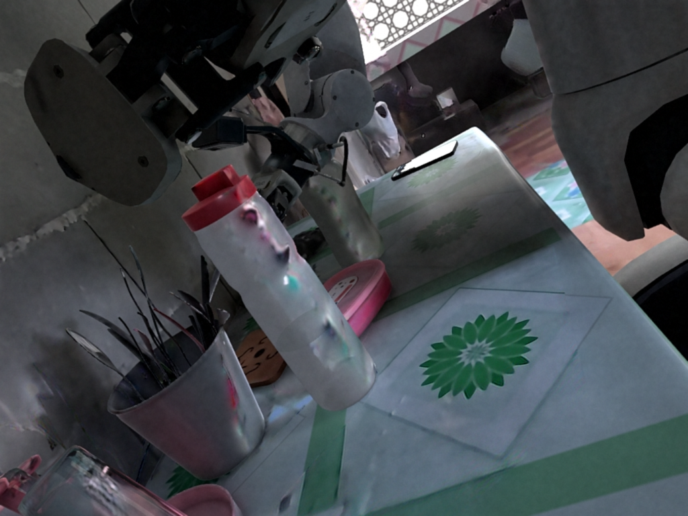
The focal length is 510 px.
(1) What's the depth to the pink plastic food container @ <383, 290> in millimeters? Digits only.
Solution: 697
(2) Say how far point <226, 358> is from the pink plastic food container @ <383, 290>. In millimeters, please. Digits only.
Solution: 246
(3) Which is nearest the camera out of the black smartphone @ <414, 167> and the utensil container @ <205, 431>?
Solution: utensil container
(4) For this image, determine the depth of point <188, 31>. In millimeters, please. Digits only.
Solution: 156
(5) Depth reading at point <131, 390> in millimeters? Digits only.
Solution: 580
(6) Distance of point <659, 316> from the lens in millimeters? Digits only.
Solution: 855
